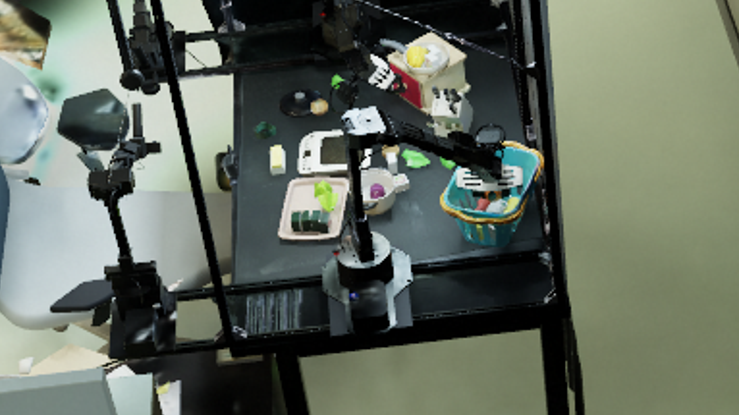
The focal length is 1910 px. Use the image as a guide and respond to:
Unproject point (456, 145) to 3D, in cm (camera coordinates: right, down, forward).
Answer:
(19.1, -13.6, 421.8)

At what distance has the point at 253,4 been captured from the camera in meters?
5.188

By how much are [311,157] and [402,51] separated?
1.223 feet

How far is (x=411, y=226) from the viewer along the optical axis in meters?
4.564

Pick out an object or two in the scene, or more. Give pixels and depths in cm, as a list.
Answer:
- pale pink rectangular board [294,199]: 468.4 cm

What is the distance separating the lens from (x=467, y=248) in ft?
14.720

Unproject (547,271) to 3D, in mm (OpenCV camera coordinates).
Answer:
(407, 146, 4400)

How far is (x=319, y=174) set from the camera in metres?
4.717

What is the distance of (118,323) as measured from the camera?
172.96 inches

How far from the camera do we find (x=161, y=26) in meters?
3.744

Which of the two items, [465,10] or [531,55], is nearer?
[531,55]

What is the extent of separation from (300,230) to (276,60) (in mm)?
686

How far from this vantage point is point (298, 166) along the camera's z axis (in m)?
4.780

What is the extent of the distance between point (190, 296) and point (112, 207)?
0.360 meters

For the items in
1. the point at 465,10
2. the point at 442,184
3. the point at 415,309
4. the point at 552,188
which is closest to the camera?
the point at 552,188

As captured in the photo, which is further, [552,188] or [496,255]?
[496,255]

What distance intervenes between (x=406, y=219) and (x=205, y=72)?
0.828 metres

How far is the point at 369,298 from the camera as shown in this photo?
4.264m
